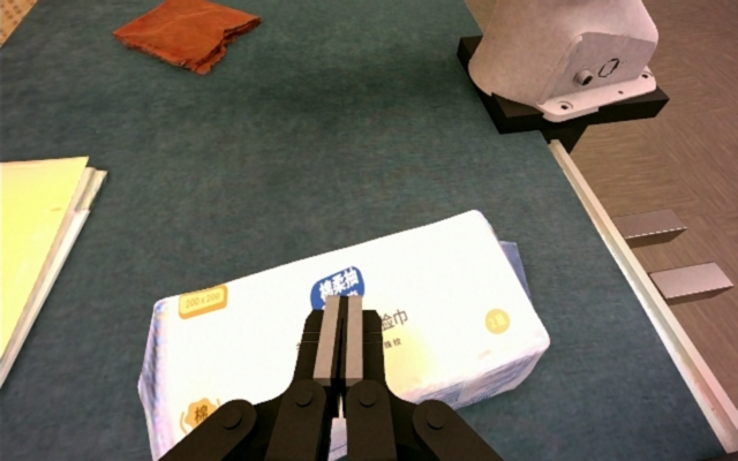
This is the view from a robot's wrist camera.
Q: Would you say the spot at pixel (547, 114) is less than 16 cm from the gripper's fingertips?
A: no
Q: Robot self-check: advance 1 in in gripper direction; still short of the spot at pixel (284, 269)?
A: yes
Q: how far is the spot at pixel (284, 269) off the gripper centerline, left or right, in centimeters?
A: For the fingers to line up with the spot at pixel (284, 269), the hand should shift 4.2 cm left.
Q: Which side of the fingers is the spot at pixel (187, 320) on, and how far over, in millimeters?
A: Relative to the jaws, the side-to-side position of the spot at pixel (187, 320) is 91 mm left.
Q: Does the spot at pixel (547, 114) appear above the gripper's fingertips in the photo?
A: Yes.
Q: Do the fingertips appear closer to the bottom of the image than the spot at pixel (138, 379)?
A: No.
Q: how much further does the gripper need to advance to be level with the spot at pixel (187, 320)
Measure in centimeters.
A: In the pointing direction, the distance still to close between the jaws and the spot at pixel (187, 320) is 4.2 cm.
